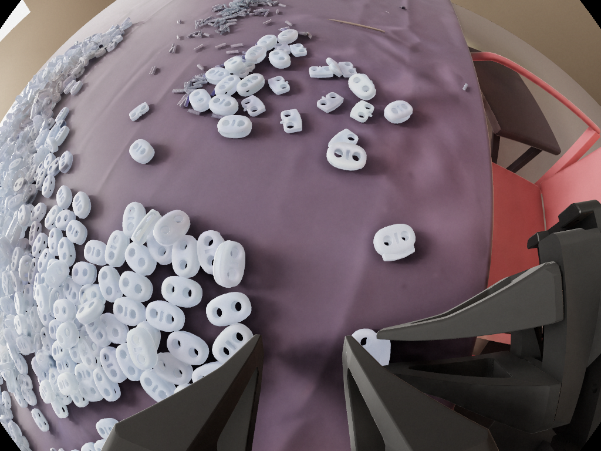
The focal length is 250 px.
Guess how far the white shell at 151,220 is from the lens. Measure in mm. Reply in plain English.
The z-distance from the camera to the white shell at 151,220 is 126 millimetres.
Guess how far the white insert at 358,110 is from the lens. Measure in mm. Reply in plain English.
The z-distance from the camera to the white insert at 358,110 is 148 millimetres.
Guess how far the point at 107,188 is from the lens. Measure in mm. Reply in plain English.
The z-distance from the camera to the point at 107,188 is 139 millimetres.
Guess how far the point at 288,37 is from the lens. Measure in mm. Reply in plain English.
The z-distance from the camera to the point at 288,37 is 176 millimetres.
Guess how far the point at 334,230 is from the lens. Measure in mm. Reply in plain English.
The z-distance from the camera to the point at 334,230 is 127 millimetres.
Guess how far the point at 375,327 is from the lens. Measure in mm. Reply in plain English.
The z-distance from the camera to the point at 375,327 is 111 millimetres.
